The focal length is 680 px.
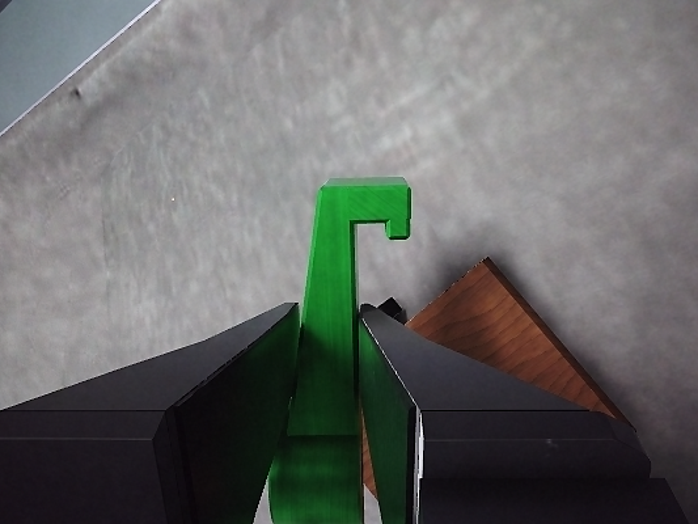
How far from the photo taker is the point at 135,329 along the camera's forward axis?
0.999 feet

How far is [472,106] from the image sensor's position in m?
0.196

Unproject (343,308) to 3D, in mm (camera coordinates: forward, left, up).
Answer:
(141, 1, -10)

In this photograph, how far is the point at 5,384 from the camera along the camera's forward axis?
0.375m

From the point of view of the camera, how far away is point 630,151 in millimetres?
177

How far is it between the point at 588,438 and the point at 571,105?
126 mm

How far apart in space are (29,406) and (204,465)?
2.4 cm

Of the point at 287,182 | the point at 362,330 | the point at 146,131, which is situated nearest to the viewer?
the point at 362,330

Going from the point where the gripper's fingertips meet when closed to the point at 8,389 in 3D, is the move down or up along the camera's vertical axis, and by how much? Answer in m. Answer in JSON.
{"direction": "down", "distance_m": 0.058}

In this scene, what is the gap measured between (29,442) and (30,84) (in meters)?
1.560

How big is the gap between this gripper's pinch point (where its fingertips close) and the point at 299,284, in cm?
9.2

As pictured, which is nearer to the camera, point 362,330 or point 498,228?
point 362,330

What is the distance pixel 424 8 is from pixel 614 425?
148 millimetres

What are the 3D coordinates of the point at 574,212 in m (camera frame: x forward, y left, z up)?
(0.189, -0.064, 0.014)

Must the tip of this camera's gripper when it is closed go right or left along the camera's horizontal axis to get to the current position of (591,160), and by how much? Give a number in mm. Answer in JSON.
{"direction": "right", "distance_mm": 71}

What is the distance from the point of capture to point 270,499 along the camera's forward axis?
14.7cm

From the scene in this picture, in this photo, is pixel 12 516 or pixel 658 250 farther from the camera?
pixel 658 250

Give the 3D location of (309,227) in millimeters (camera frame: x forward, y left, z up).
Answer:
(238, 14, 12)

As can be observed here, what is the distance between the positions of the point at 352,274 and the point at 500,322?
0.080m

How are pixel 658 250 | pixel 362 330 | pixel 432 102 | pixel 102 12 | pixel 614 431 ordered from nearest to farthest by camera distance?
1. pixel 614 431
2. pixel 362 330
3. pixel 658 250
4. pixel 432 102
5. pixel 102 12

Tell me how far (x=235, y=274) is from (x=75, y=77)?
0.104m

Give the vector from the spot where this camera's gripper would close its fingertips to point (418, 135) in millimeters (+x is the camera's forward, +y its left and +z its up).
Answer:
(49, -26, 51)

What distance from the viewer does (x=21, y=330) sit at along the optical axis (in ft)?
1.153

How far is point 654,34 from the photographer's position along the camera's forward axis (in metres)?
0.166

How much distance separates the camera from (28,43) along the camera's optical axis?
1415 mm

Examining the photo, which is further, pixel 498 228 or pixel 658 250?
pixel 498 228

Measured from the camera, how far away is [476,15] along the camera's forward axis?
18.7 cm
